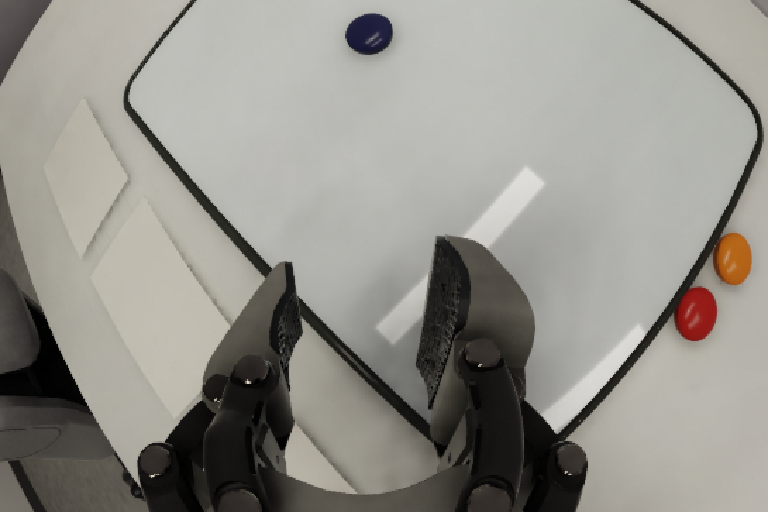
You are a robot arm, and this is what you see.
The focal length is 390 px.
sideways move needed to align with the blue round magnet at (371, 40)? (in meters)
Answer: Right by 0.008 metres.
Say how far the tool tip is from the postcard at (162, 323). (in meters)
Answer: 0.189 metres.
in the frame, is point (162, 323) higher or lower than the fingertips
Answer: Lower.
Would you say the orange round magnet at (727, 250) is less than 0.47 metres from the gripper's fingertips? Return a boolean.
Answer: True
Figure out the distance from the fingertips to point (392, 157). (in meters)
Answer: 0.098 metres.
